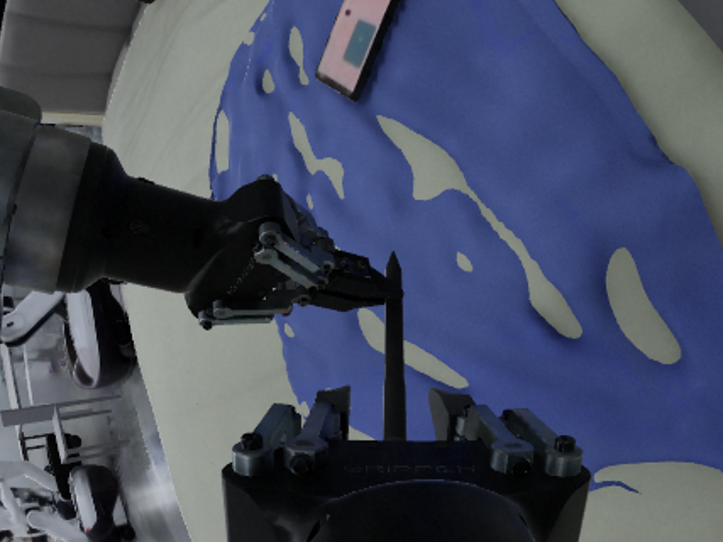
Tell me the distance between the camera and the smartphone at (376, 0).

Approx. 421 millimetres

distance from the blue cloth at (510, 61) to the pen at (393, 324)?

Approx. 212 millimetres

Based on this photo, what's the distance between the point at (642, 231) and the smartphone at (376, 0)?

Approx. 315 millimetres

What's the z-distance of the point at (708, 314) from the camera?

Approx. 243 millimetres

Need the camera-distance difference: the point at (251, 27) minus the blue cloth at (510, 61).

Approx. 288 millimetres

